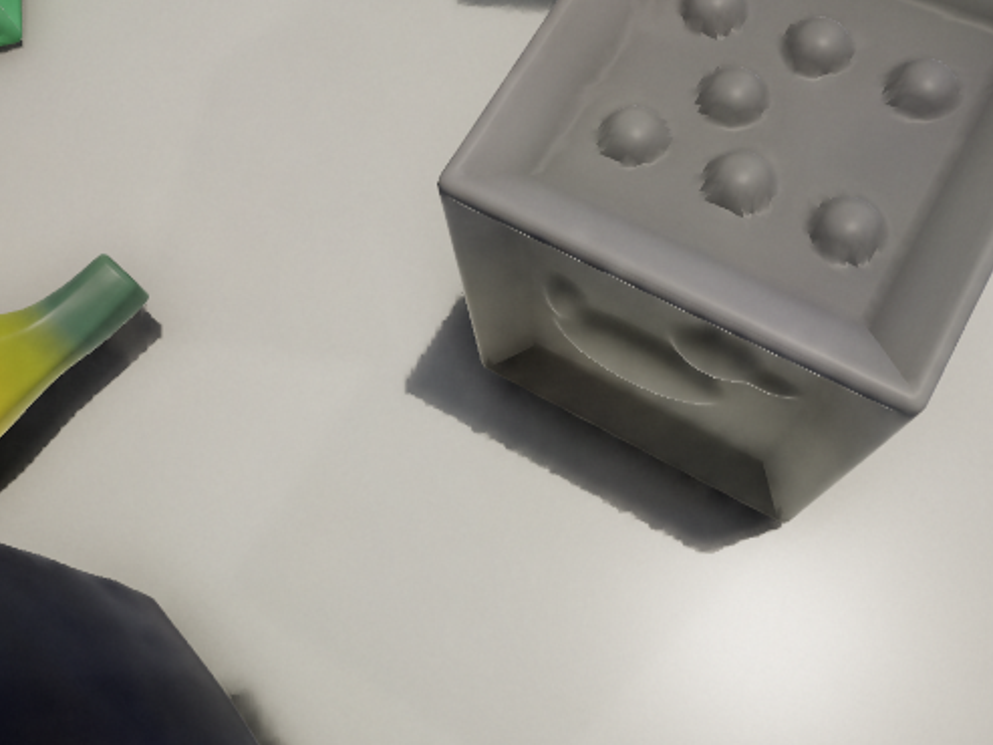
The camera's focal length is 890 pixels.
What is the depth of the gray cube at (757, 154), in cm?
9.1
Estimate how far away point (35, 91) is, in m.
0.172
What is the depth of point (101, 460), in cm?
14.7
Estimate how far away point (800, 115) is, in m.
0.097
